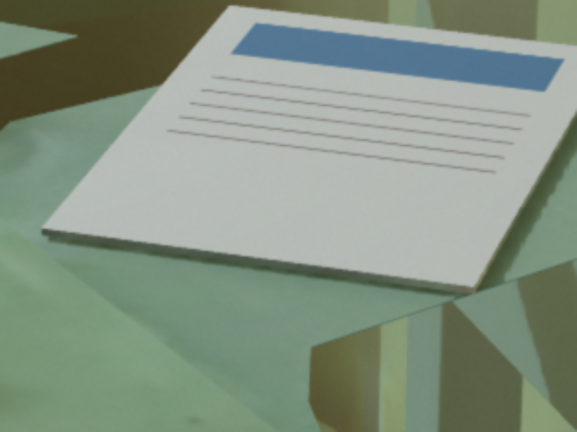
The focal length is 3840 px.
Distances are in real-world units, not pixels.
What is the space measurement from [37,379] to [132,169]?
78 mm

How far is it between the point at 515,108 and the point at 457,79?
0.62 inches

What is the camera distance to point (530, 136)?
63.9 cm

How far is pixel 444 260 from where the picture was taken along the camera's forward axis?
1.950ft

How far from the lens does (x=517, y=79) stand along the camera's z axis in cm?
66.1

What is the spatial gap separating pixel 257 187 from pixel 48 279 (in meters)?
0.048

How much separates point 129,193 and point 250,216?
2.1 centimetres

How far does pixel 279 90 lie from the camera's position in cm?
65.5

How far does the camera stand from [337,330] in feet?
1.891

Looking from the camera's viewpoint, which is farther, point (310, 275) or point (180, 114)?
point (180, 114)

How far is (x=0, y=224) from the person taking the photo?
1.977 ft

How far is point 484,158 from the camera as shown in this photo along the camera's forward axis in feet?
2.068

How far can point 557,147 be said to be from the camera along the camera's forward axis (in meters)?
0.637

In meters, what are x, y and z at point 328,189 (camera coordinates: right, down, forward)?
(0.006, -0.004, 0.618)

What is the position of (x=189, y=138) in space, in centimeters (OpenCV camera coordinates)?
(-1.6, -1.3, 63.6)
